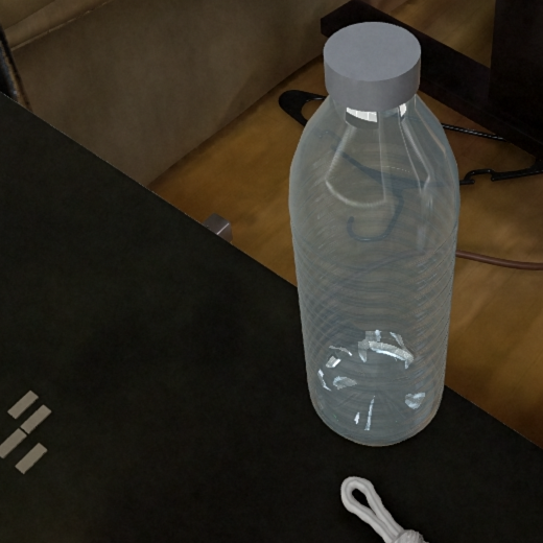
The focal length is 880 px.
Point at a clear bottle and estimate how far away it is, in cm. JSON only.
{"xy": [387, 197], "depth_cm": 27.8}
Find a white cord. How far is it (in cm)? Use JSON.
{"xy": [391, 528], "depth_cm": 35.1}
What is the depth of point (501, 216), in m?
1.08
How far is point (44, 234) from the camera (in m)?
0.49
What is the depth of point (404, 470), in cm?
38.0
